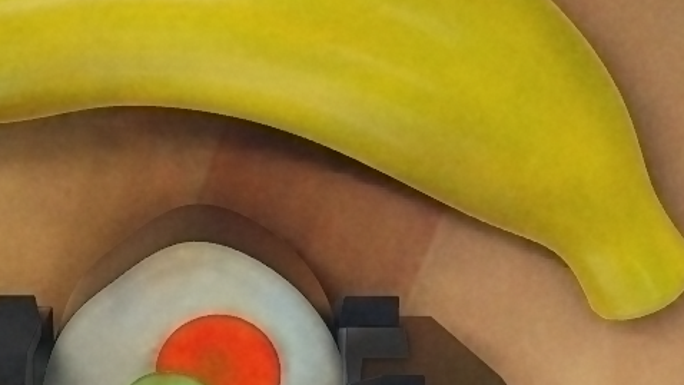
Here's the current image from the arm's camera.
Estimate the extra distance from the camera to point <424, 248> compared with point <525, 12>. Answer in cm. Leave out the unit.
=> 2.8
the depth at the yellow banana at <441, 60>? Answer in cm. Leave out the unit.
=> 16.6
Measure the straight-line distance from the yellow banana at <441, 60> to point <464, 175>. Answer in cm. Leave out the unit.
=> 1.5
Let me know whether point <296, 106> is farther from the camera than 28 cm. Write 1 for yes and 0 for no.
=> 0
Report the depth value at point <464, 175>. Answer in cm. Leave out the unit.
=> 17.4
How far away does point <617, 72> sit from the point where this was shot? Answer in cm. Leave out the unit.
=> 19.7
In this photo, does point <524, 312> lie less than 11 cm from the point the shot was taken from? Write 1 for yes and 0 for no.
=> 0
